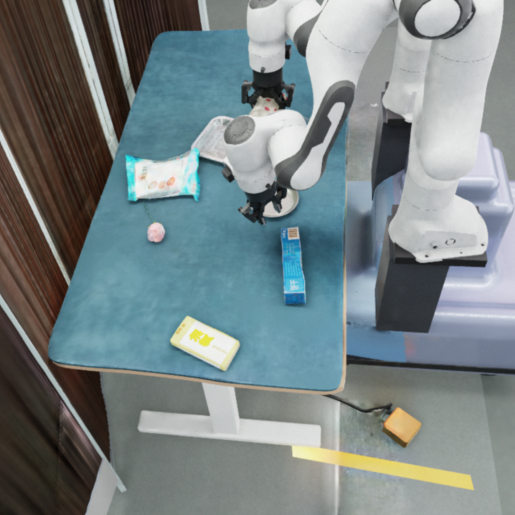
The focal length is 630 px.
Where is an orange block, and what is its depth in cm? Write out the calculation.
Pixel: (404, 424)
Edges: (388, 436), (406, 413)
Size in the image = sqrt((406 - 388)**2 + (436 - 413)**2) = 29 px
Physical size ~ 9.3 cm
Depth = focal length * physical size / size in the image = 630 * 9.3 / 29 = 202.0 cm
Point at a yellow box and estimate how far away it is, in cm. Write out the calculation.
Pixel: (194, 330)
Edges: (177, 328), (234, 356)
Size in the image = sqrt((234 - 177)**2 + (356 - 328)**2) = 64 px
Physical size ~ 15.1 cm
Depth = focal length * physical size / size in the image = 630 * 15.1 / 64 = 148.6 cm
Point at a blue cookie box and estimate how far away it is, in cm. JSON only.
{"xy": [293, 292], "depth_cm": 144.4}
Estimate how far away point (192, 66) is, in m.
2.118
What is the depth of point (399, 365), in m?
1.958
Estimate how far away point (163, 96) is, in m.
2.042
